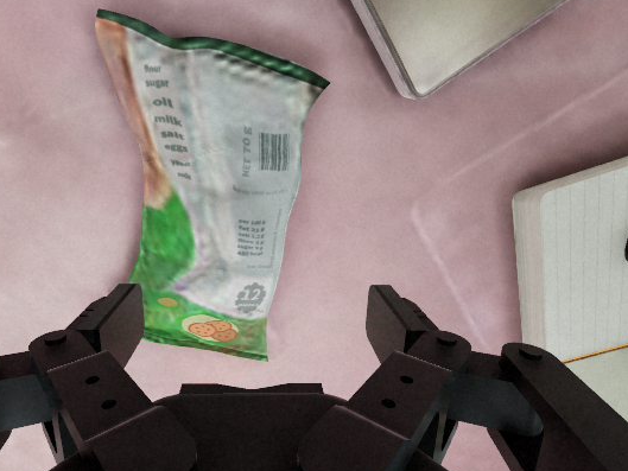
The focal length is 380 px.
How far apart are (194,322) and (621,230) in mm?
265

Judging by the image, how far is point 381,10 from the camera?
184 millimetres

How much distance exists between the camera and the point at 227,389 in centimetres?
8.0

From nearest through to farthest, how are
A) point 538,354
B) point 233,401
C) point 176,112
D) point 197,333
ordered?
1. point 233,401
2. point 538,354
3. point 176,112
4. point 197,333

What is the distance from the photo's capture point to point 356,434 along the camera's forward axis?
0.192 ft

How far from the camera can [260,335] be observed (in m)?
0.249

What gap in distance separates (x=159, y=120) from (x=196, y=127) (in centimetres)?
1.9

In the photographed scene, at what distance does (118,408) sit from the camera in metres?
0.062

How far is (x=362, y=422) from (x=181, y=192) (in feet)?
0.539

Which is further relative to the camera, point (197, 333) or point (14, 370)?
point (197, 333)

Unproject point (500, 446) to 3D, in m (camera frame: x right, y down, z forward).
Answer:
(0.045, 0.053, 0.099)

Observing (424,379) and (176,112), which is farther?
(176,112)

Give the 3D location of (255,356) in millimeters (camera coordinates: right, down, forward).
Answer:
(-43, 86, 261)

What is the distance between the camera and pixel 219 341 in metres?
0.249

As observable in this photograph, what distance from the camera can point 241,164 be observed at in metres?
0.188

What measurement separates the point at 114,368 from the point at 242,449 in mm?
31

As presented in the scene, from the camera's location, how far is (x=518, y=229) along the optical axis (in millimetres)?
263
